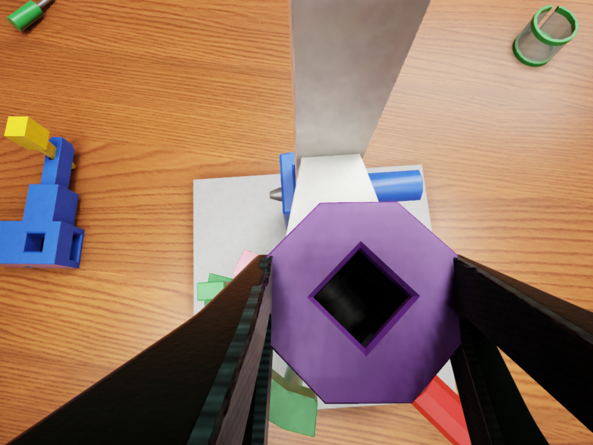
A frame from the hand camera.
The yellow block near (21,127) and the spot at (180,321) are 19 centimetres apart.
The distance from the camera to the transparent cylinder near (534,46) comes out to 33 centimetres.
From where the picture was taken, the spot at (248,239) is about 30 centimetres away.
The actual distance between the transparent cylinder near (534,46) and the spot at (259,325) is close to 40 centimetres.
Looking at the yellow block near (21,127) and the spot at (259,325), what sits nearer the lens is the spot at (259,325).
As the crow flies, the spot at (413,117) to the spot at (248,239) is 19 centimetres.
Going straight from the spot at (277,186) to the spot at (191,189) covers 8 centimetres.
